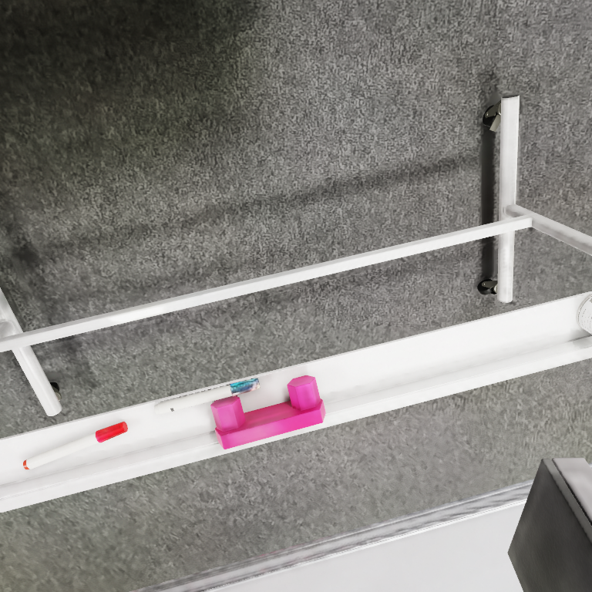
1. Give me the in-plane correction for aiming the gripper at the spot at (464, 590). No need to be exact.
Needs 15 cm to the right and 35 cm down to point at the spot at (464, 590).
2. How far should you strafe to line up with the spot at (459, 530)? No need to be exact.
About 16 cm to the right, I think.
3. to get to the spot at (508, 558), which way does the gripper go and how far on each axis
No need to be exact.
Go 20 cm to the right, 35 cm down and 20 cm forward.
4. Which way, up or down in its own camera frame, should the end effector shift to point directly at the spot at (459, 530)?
Down, in the camera frame.
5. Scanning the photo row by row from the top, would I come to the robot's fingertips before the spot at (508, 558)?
Yes.
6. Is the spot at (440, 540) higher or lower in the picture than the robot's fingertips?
In the picture, the spot at (440, 540) appears lower than the robot's fingertips.
